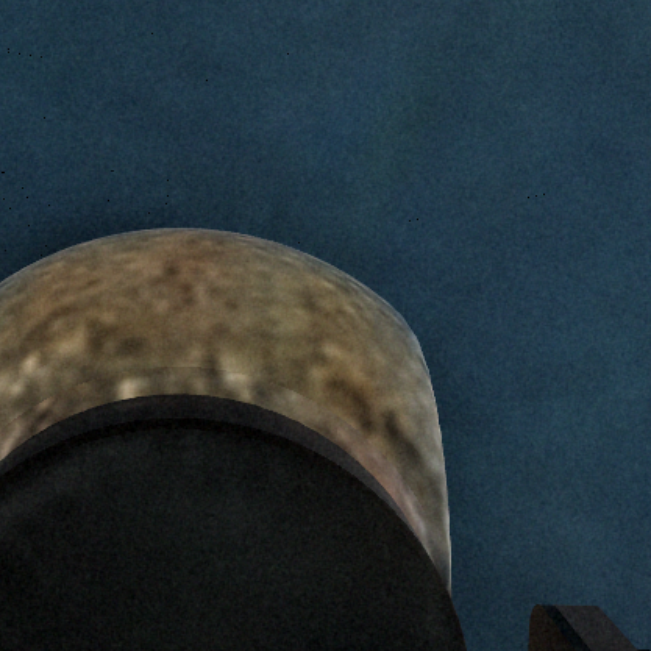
I wonder if the surface at <475, 597> is further away from the camera than the clear jar at <91, 348>. yes
How much distance separates the camera from the surface at <99, 241> (cm)? A rough figure will do. approx. 17 centimetres
Say the depth of the surface at <426, 467>. Give it in cm. A rough figure will do. approx. 16 centimetres
Say whether the surface at <456, 142> is located less than 10 centimetres from the camera that shot this. no
